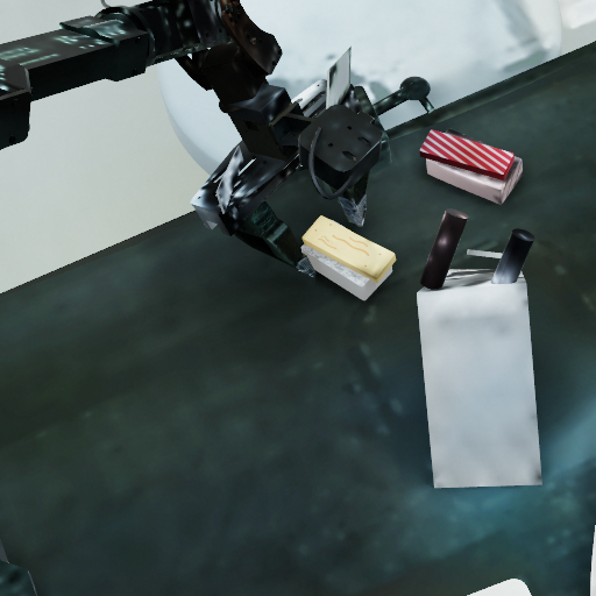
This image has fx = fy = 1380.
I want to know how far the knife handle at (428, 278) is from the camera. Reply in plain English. I'd say 92.2 centimeters.
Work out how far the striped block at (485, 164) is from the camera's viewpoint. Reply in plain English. It's about 109.9 centimeters away.
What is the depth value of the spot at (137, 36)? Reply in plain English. It's about 85.7 centimeters away.
